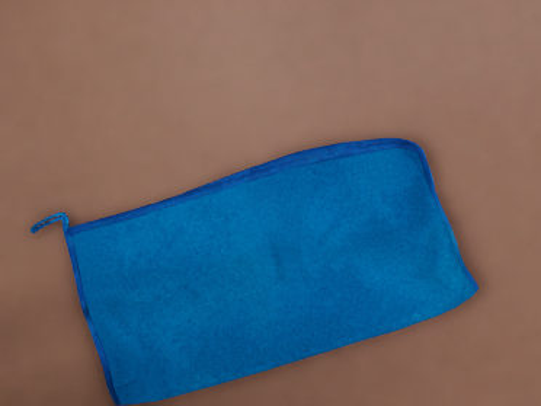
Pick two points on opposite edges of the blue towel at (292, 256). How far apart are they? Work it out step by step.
True size ≈ 29.3 cm
Edge pixels: (82, 313), (446, 215)
Size in the image = √((446 − 82)² + (313 − 215)²) = 377 px
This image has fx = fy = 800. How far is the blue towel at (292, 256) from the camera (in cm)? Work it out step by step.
Distance from the camera = focal length × true size ÷ size in the image = 800 × 29.3 ÷ 377 = 62.2 cm
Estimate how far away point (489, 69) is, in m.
0.624
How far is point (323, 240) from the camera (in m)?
0.622
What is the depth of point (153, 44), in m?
0.629
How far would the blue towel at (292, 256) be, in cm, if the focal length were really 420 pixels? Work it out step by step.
Distance from the camera = focal length × true size ÷ size in the image = 420 × 29.3 ÷ 377 = 32.6 cm
